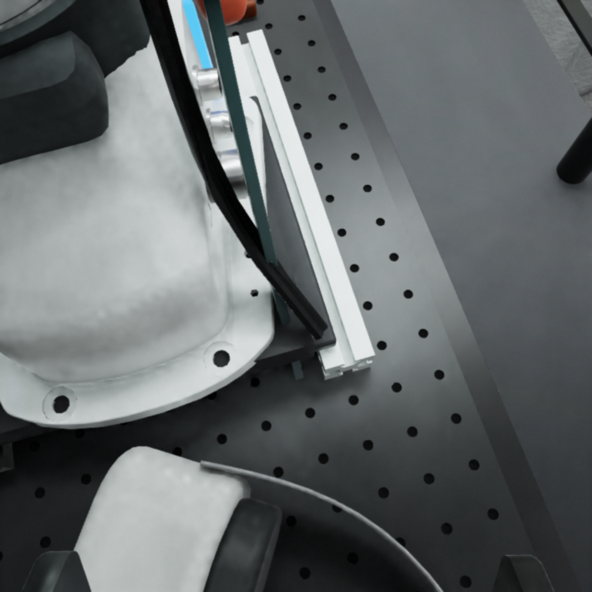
is the spot at [245, 103] more distant from the lens than the headset located at [197, 509]
Format: JSON
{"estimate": true}

By how much does the camera's distance to the spot at [130, 257] exceed its distance to the spot at [23, 65] in centimetres? Format: JSON
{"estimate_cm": 4.3}

Find the depth of the spot at [181, 531]. Measure in centimetres. Format: JSON
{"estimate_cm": 21.4}

Next: the spot at [175, 186] or the spot at [263, 75], which is closer to the camera? Format: JSON
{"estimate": "spot at [175, 186]"}

the depth at the spot at [496, 34] in centimetres? Format: JSON
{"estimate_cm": 40.9}

Give the 3D distance separating the spot at [263, 75] and the headset located at [197, 509]. Measure in centimetres. Format: JSON
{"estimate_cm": 26.5}

